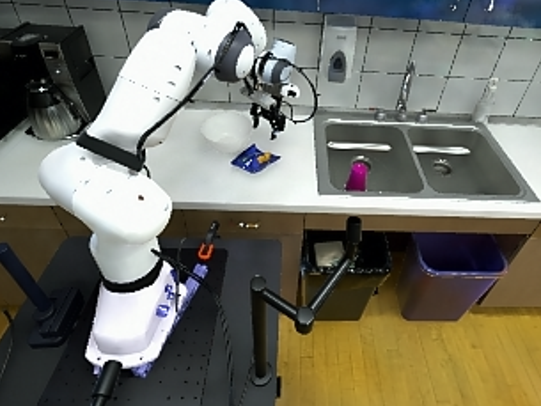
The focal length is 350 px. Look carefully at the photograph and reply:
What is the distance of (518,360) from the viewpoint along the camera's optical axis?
1699 millimetres

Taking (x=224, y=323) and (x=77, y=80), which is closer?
(x=224, y=323)

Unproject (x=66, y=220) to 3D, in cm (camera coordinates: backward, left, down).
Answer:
(-138.8, 69.8, 2.7)

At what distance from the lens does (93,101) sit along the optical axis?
58.68 inches

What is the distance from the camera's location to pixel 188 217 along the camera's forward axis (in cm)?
133.9

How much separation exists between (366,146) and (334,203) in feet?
1.717

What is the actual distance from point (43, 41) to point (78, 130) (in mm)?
352

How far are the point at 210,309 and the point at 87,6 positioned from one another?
124.9 centimetres

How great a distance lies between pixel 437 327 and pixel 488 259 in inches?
17.94

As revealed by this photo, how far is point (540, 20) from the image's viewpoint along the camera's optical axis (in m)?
0.887

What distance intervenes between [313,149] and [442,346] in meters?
1.176

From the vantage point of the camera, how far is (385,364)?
1726 mm

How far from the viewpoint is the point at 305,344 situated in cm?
180.0

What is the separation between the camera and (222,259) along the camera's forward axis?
100.8cm

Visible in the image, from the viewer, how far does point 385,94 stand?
5.020ft

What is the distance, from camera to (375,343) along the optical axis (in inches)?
70.37

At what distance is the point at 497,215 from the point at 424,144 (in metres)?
0.505

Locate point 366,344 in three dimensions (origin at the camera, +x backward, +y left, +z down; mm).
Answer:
(-1785, -491, 637)

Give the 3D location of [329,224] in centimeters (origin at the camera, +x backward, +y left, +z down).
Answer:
(-133.0, -24.1, 5.5)
